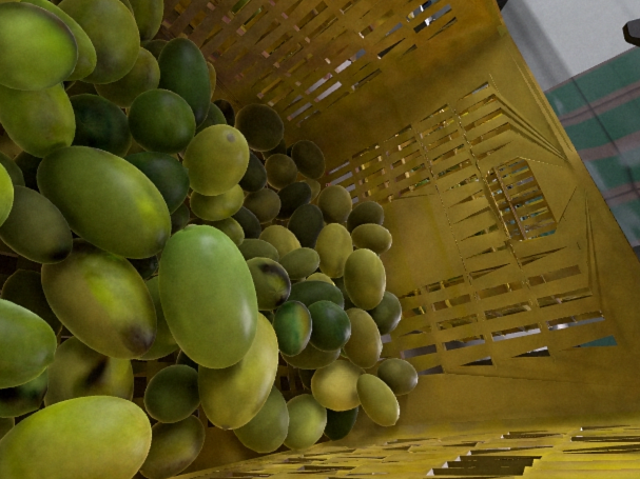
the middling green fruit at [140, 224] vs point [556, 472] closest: point [556, 472]
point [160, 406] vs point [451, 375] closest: point [160, 406]
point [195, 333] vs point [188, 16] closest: point [195, 333]
